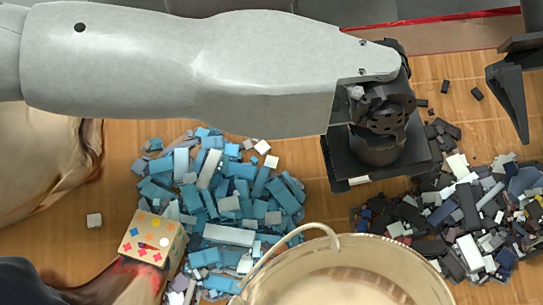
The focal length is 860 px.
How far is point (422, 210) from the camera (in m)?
1.00
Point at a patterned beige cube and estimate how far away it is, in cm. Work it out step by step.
Pixel: (159, 234)
Endpoints: (127, 230), (182, 255)
Apparent size = √((182 - 127)² + (255 - 230)²) = 60 px
Real size ≈ 7.2 cm
Distance from the camera = focal length × real size / apparent size = 860 × 7.2 / 60 = 103.2 cm
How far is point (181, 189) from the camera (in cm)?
101.8
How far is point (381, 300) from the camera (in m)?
0.97
